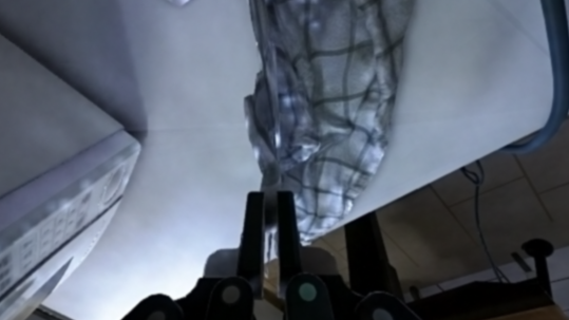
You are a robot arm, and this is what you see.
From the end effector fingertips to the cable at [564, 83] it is two hundred sixteen millimetres.
